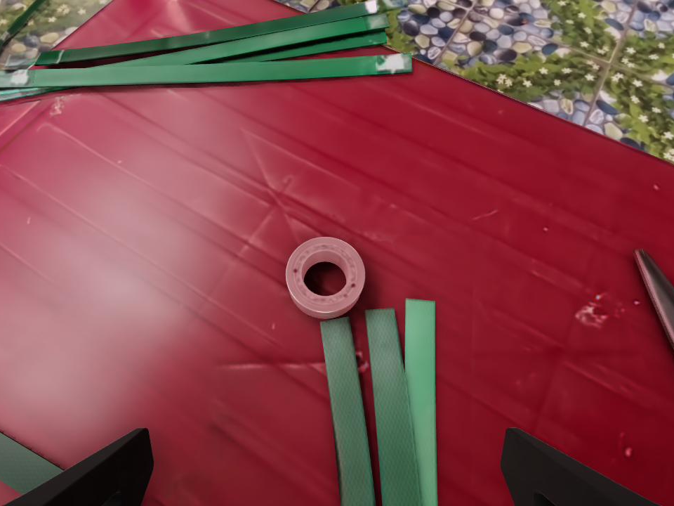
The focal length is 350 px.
Q: Which way should the end effector shift to line up with the green strip at 76,77, left or right?
A: left
Q: wrist cam: the green strip at 76,77 above or below the jaws' center line, how far
Say it as you would aloud.
A: thirteen centimetres up
Q: how far till the fingertips are even with the green strip at 76,77
Say it as you would aloud.
A: nineteen centimetres
Q: Find the gripper-frame vertical offset from the pointing axis to the tape roll at 315,254. Say it as you would aloud.
A: three centimetres up
